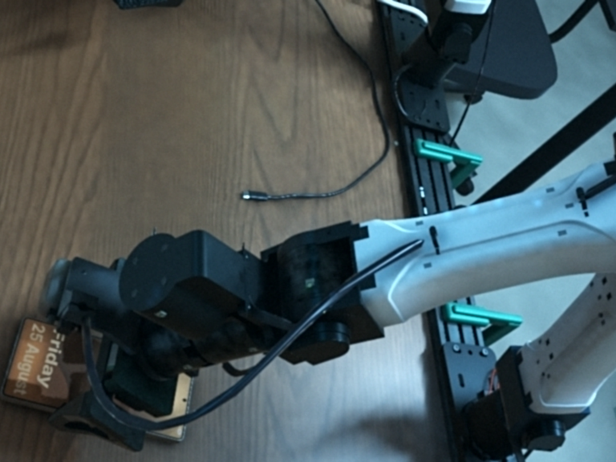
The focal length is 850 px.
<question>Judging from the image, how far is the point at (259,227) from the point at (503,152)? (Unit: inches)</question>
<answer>Roughly 67.1 inches in a straight line.</answer>
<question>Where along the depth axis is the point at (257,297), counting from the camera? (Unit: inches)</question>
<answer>Depth: 23.2 inches.</answer>
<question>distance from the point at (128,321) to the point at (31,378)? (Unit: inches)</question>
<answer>They're about 5.4 inches apart.</answer>
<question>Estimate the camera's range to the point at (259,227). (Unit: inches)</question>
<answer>Approximately 36.7 inches.</answer>
